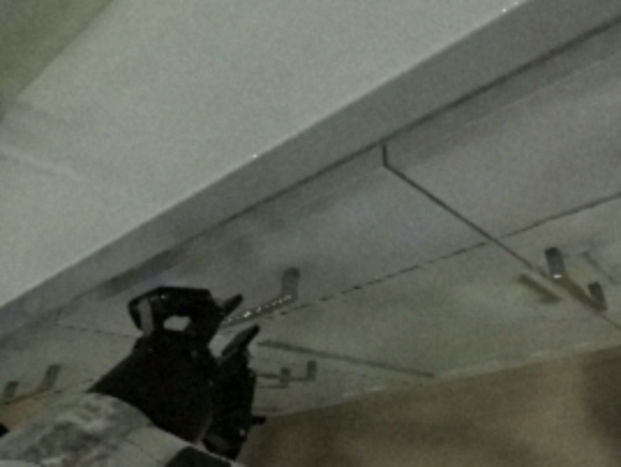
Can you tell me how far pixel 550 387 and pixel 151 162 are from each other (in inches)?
36.79

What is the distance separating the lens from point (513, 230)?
0.38 metres

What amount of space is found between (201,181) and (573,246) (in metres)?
0.34

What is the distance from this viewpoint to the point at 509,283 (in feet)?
1.62

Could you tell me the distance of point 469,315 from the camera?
63.3 cm

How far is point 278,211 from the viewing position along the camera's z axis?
376 millimetres

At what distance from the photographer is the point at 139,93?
50.1 cm

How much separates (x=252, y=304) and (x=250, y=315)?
7.4 centimetres

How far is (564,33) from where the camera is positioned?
16.9cm

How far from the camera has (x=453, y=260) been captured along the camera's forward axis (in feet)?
1.44

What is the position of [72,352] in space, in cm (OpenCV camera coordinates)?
(-29.3, 14.1, 74.0)

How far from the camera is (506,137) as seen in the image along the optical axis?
0.26m

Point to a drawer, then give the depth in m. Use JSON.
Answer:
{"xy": [386, 230], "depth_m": 0.386}

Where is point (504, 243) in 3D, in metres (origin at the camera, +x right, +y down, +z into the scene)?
(0.189, 0.008, 0.402)

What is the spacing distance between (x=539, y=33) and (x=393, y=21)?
0.08m
